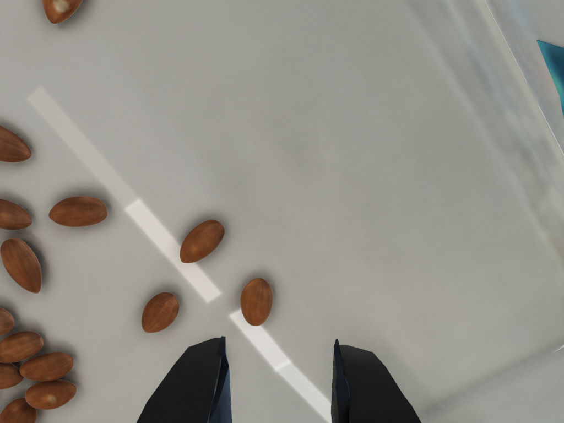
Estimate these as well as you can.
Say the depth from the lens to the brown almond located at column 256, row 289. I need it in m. 0.177 m from the camera.
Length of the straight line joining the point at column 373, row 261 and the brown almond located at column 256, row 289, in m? 0.043 m
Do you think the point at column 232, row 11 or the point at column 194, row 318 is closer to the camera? The point at column 232, row 11 is closest.
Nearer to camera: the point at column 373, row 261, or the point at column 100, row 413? The closer one is the point at column 373, row 261.
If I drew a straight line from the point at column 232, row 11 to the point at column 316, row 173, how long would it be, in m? My estimate is 0.057 m.
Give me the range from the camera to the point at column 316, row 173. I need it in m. Somewhere near 0.167 m.
